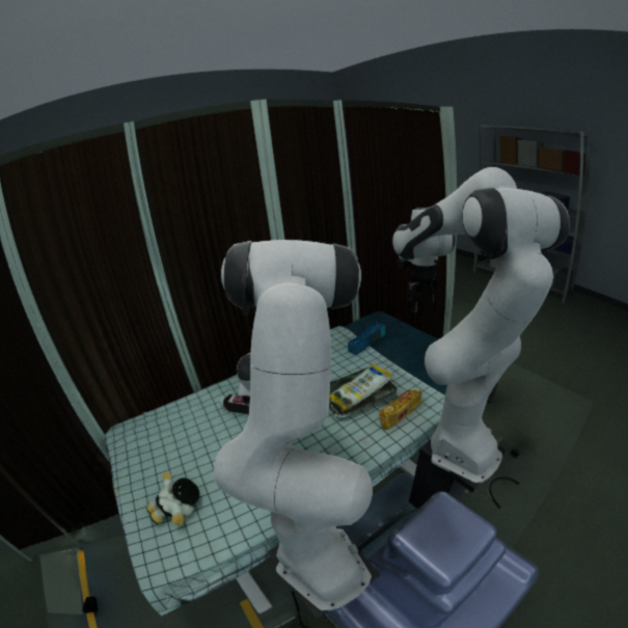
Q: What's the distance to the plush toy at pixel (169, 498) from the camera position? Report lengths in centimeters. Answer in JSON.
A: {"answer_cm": 71.6}
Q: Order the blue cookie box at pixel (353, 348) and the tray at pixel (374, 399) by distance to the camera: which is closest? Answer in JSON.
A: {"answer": "tray"}
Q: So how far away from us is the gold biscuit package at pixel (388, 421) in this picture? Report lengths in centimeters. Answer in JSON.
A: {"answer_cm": 95.2}
